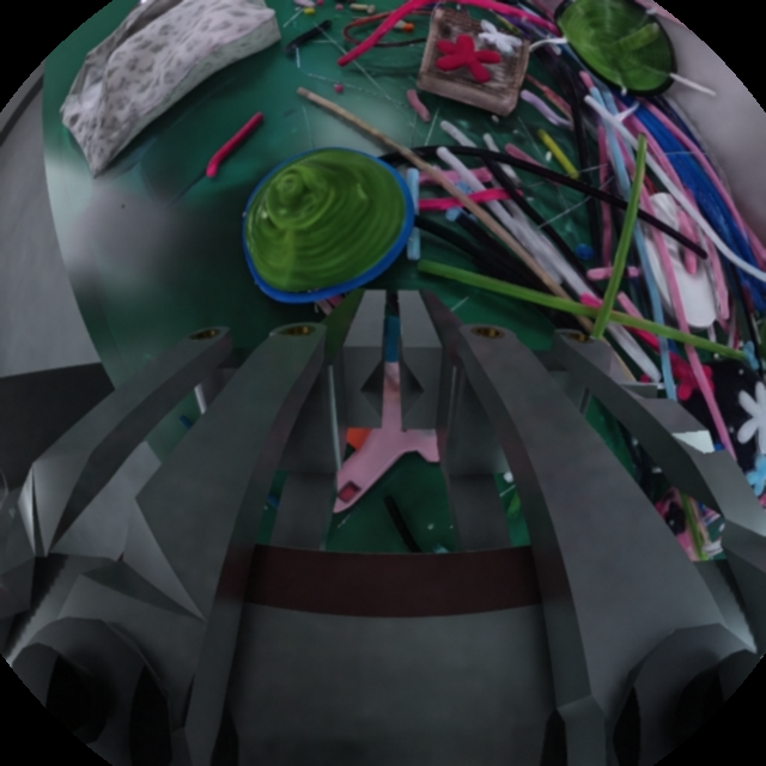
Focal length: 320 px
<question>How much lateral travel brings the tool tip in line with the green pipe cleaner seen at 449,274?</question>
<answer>3.6 centimetres right.</answer>
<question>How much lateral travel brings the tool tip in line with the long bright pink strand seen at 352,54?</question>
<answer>3.1 centimetres left.</answer>
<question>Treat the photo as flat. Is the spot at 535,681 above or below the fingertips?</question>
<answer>Below.</answer>
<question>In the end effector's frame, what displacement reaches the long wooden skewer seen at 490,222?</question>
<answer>6.3 centimetres right, 4.2 centimetres up, 9.2 centimetres forward.</answer>
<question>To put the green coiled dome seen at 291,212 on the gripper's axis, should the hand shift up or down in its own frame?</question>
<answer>Up.</answer>
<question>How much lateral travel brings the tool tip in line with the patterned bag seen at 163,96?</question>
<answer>19.8 centimetres left.</answer>
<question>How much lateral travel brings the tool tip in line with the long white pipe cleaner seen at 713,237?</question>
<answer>25.8 centimetres right.</answer>
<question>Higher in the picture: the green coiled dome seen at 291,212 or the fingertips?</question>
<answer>The green coiled dome seen at 291,212.</answer>
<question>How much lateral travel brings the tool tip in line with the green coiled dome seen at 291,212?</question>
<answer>5.5 centimetres left.</answer>
